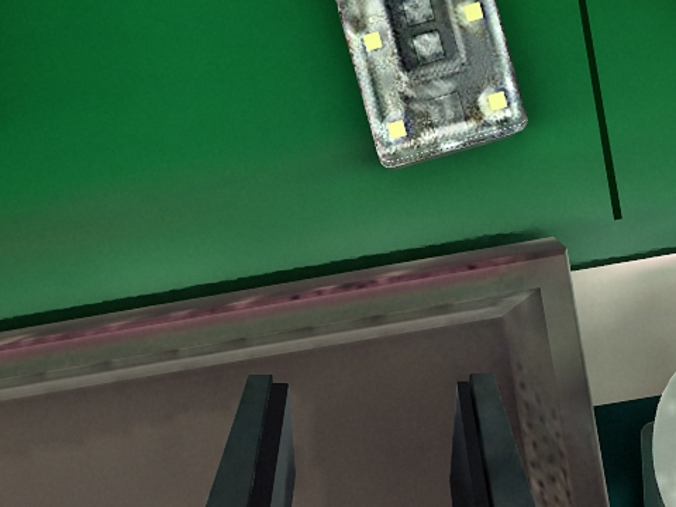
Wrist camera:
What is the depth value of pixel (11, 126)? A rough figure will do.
Roughly 25 cm.
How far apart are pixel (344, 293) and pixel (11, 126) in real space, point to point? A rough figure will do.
Roughly 13 cm.
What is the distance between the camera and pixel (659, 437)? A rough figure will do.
Roughly 17 cm.
